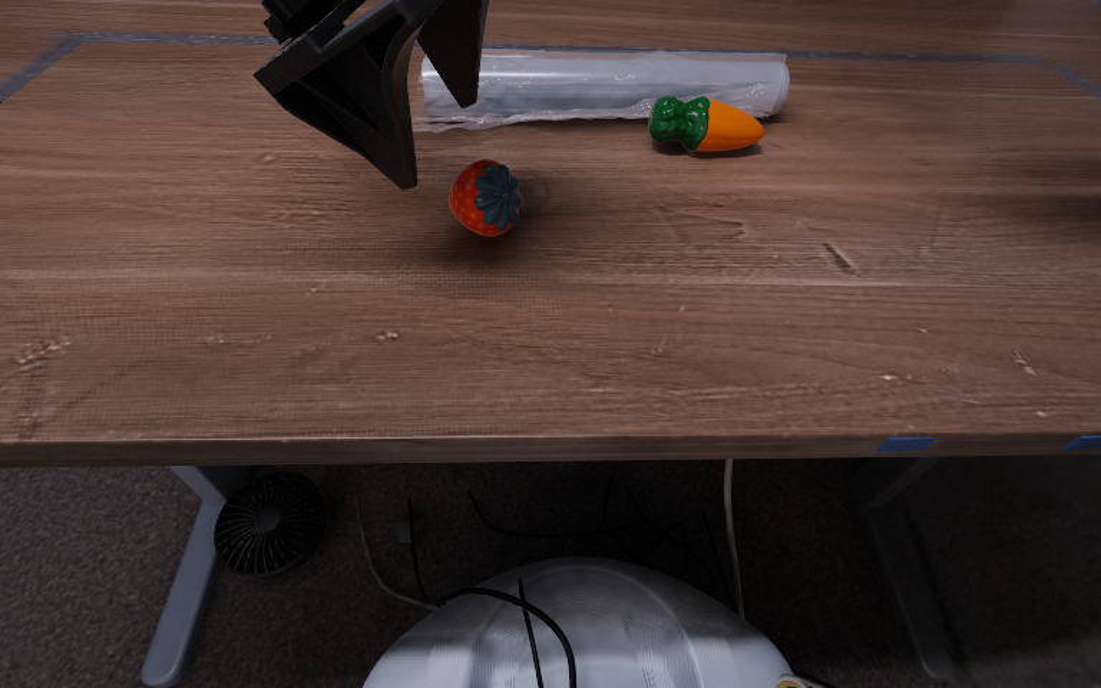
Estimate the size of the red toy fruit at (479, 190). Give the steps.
True size: about 4.5 cm
Endpoints: (461, 172), (513, 224)
Apparent size = sqrt((513 - 461)^2 + (224 - 172)^2) = 74 px
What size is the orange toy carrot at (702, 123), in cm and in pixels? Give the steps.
True size: about 8.8 cm
Endpoints: (647, 123), (759, 123)
Apparent size = 759 - 647 = 112 px
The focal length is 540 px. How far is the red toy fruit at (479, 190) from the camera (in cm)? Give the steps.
Distance = focal length * true size / apparent size = 540 * 4.5 / 74 = 32.8 cm
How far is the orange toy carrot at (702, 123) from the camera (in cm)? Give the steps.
Distance = focal length * true size / apparent size = 540 * 8.8 / 112 = 42.4 cm
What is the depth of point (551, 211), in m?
0.377
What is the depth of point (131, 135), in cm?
41.4
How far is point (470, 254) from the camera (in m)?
0.343
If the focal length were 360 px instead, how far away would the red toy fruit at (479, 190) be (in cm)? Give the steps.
Distance = focal length * true size / apparent size = 360 * 4.5 / 74 = 21.9 cm
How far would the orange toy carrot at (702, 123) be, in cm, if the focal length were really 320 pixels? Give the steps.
Distance = focal length * true size / apparent size = 320 * 8.8 / 112 = 25.1 cm
